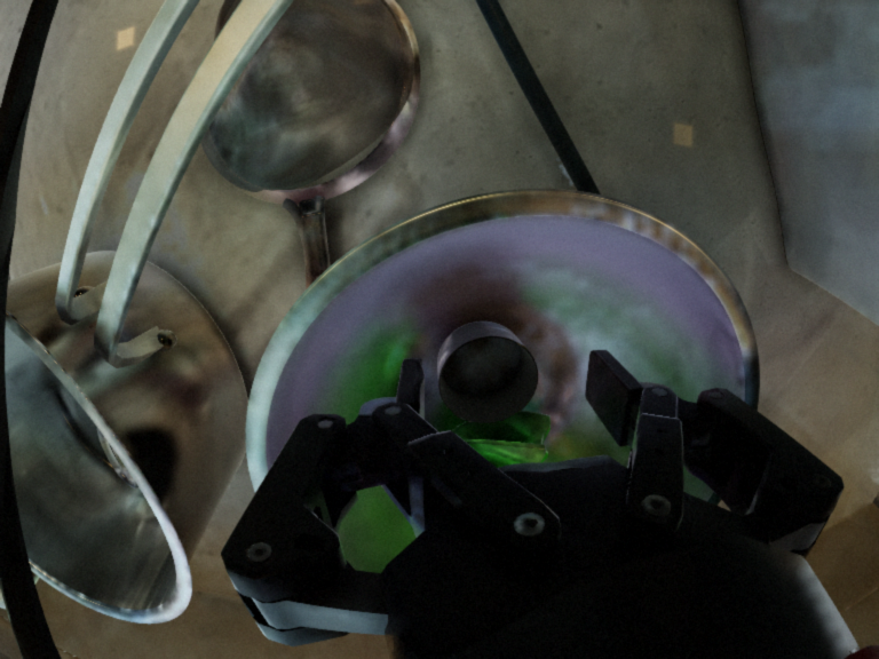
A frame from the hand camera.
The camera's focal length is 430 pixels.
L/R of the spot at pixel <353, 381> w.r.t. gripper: left
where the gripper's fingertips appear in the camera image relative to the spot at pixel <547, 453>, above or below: above
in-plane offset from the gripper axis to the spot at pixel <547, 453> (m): right: 0.032, then down: 0.063
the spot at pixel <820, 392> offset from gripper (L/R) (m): right: 0.264
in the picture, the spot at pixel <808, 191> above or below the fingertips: above
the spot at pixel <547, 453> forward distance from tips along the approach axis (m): 0.026
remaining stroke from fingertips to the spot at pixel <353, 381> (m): 0.019
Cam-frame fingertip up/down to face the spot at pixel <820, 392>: down
